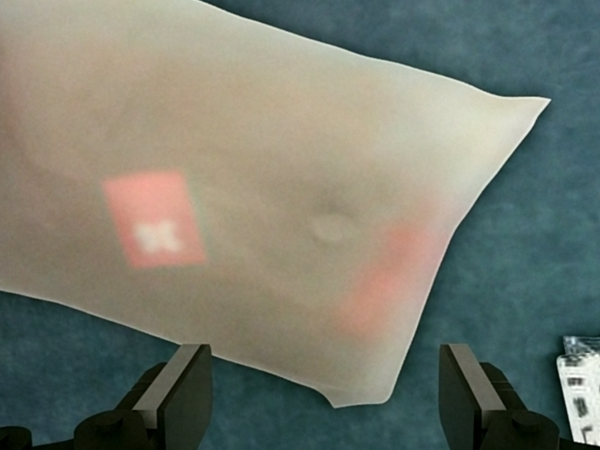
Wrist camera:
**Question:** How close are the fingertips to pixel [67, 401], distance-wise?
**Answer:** 0.334 m

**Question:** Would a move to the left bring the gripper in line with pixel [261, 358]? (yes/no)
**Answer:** yes

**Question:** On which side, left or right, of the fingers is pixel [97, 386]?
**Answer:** left

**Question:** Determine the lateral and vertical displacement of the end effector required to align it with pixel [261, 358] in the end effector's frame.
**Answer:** 0.047 m left; 0.078 m down

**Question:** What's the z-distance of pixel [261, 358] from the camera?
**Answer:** 0.343 m

